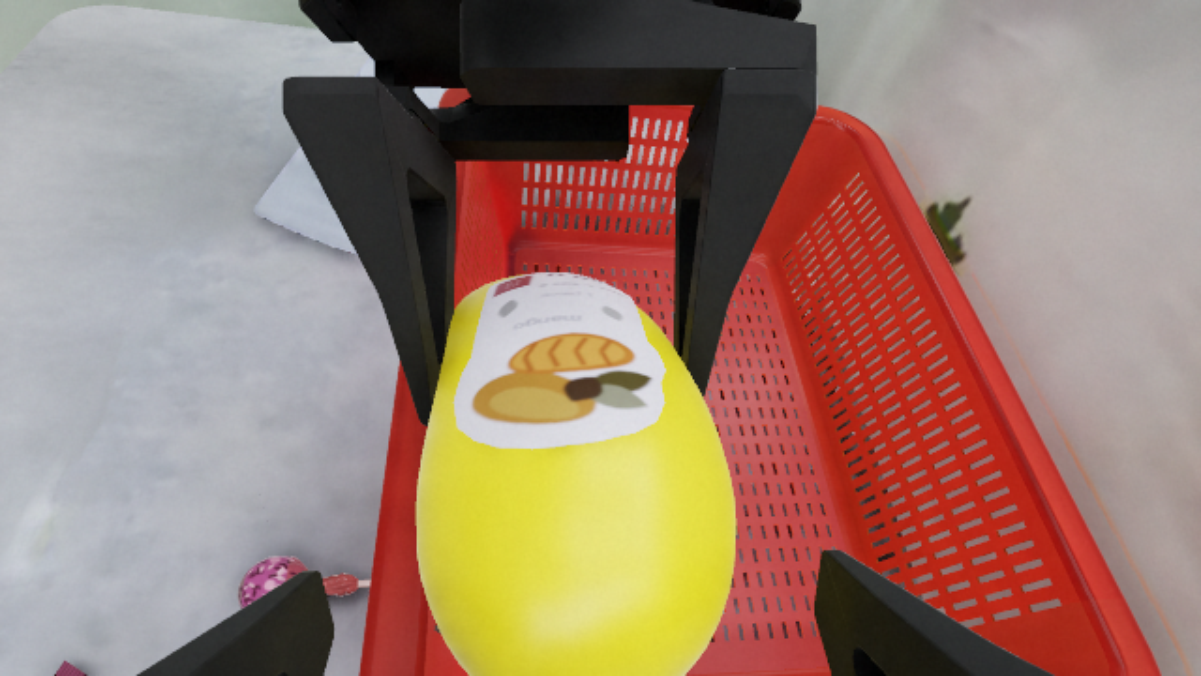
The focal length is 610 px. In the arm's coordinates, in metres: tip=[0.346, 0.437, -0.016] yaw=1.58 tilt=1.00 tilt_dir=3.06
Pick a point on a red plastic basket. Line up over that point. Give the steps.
Red plastic basket: at (1055, 522)
Where the gripper would land: (557, 625)
Error right in the image ≈ 0.200 m
Error up in the image ≈ 0.047 m
Image right, in the arm's axes = (cos(yaw), sin(yaw)) = (cos(1.58), sin(1.58)) = (-0.009, 1.000)
Image up, in the arm's axes = (-sin(yaw), cos(yaw)) = (-1.000, -0.009)
Move = error right × image right + error up × image up = 0.200 × (-0.009, 1.000) + 0.047 × (-1.000, -0.009) = (-0.049, 0.200) m
Goal = tip + move = (0.346, 0.437) + (-0.049, 0.200) = (0.297, 0.637) m
Length of the move = √((-0.049)² + 0.200²) = 0.206 m
Lined up before the move (within 0.02 m)? 0.206 ≥ 0.02, so no
